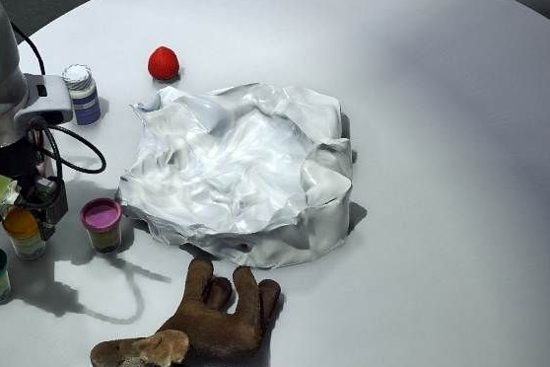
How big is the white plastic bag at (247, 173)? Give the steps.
Real size ≈ 28.3 cm
Endpoints: (136, 162), (352, 184)
Size in pixels = √((352 - 136)² + (184 - 162)²) = 217 px
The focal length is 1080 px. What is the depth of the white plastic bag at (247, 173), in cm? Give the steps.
Distance = focal length × real size / size in pixels = 1080 × 28.3 / 217 = 140.8 cm
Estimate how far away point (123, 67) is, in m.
1.622
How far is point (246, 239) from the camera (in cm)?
128.6
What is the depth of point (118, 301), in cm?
129.1
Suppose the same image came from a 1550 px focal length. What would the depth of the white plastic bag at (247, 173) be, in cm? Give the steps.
Distance = focal length × real size / size in pixels = 1550 × 28.3 / 217 = 202.1 cm
